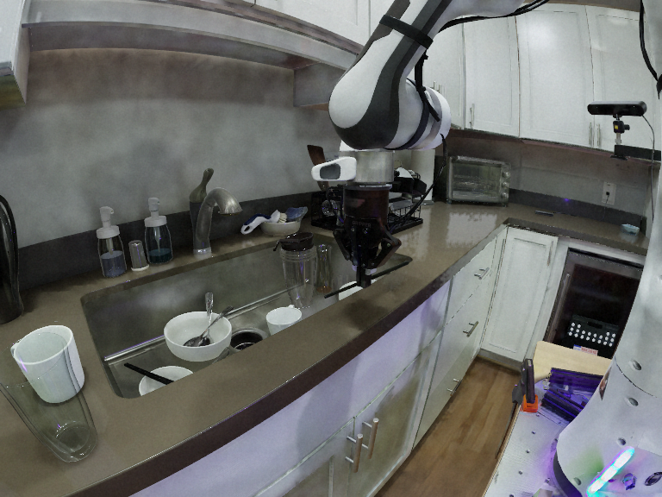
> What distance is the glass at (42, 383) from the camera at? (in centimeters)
about 15.9 cm
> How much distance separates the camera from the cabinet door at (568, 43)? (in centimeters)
about 116.8 cm
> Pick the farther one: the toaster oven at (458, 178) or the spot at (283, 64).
the toaster oven at (458, 178)
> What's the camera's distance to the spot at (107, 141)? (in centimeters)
about 62.2 cm
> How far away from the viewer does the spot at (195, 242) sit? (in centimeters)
about 78.9 cm
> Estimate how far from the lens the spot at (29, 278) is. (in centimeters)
about 51.8 cm
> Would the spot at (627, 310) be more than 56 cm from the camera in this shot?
yes
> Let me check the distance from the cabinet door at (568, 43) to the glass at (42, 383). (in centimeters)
about 228.4 cm
